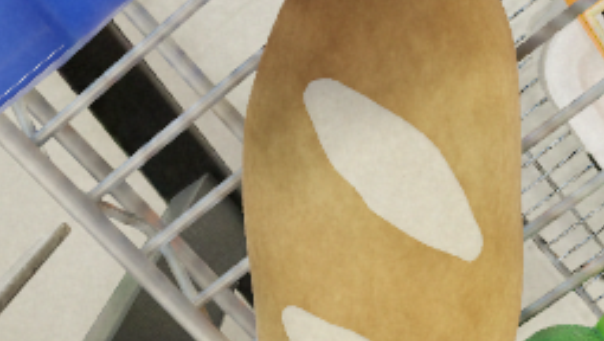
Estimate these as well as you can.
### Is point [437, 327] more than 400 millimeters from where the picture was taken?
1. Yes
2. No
2.

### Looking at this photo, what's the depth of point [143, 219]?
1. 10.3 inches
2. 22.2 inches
1.

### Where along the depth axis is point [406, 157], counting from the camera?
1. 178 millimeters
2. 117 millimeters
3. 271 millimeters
1.

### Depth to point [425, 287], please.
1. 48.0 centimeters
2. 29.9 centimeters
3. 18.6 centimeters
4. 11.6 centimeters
3.

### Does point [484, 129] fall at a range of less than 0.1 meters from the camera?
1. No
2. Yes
1.

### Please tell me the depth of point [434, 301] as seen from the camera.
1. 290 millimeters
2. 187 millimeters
2.

